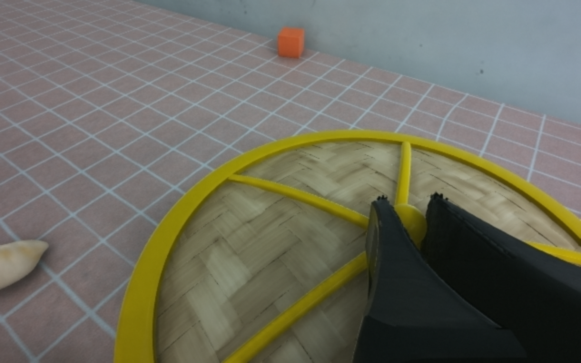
Along its own axes, the gripper should go toward the orange block located at (289, 37) by 4 centimetres left and 3 centimetres up.
